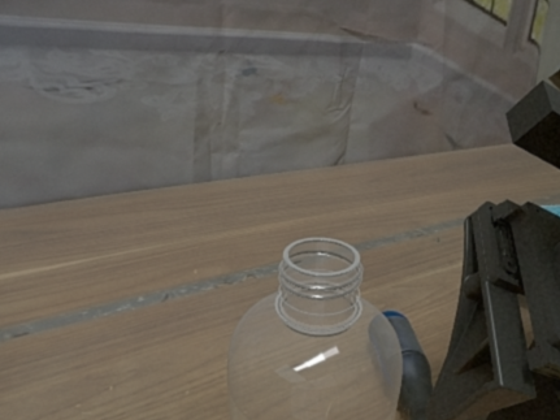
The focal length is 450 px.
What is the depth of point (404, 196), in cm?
65.8
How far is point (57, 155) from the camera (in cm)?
55.3
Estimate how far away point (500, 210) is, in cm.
23.1
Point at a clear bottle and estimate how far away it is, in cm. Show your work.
Location: (329, 341)
Endpoints: (228, 398), (398, 398)
Apparent size = 398 - 228 = 170 px
Real size ~ 5.6 cm
Distance = focal length * real size / apparent size = 450 * 5.6 / 170 = 14.8 cm
